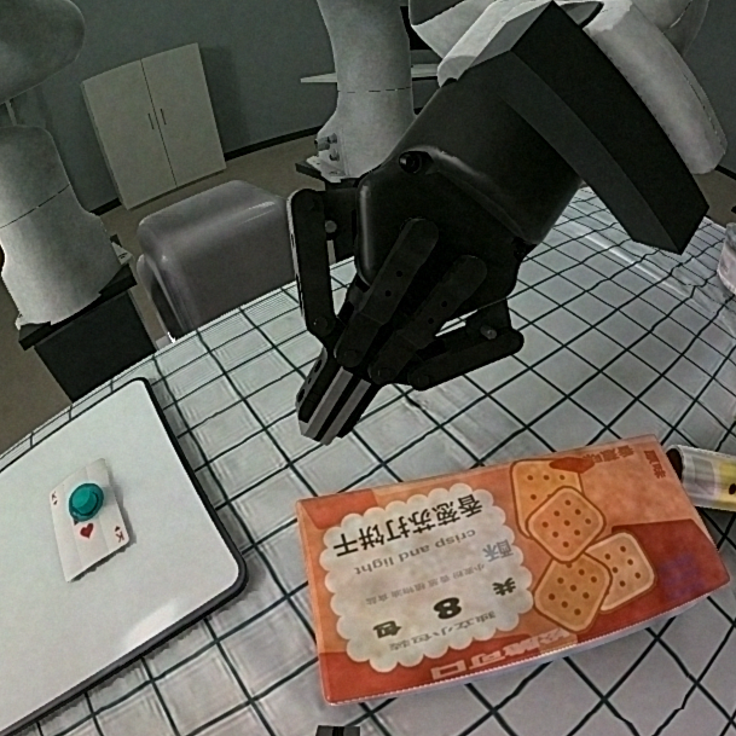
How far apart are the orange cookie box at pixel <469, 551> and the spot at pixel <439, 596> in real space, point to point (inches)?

About 0.9 inches apart.

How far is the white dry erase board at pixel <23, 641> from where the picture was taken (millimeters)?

The depth is 180 millimeters.

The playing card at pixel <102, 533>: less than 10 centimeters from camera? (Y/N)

N

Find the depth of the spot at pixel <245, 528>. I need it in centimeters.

About 24.4 centimeters.

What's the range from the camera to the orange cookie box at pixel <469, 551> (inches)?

About 6.7 inches.

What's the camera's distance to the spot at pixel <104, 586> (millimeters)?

Roughly 210 millimeters from the viewpoint.

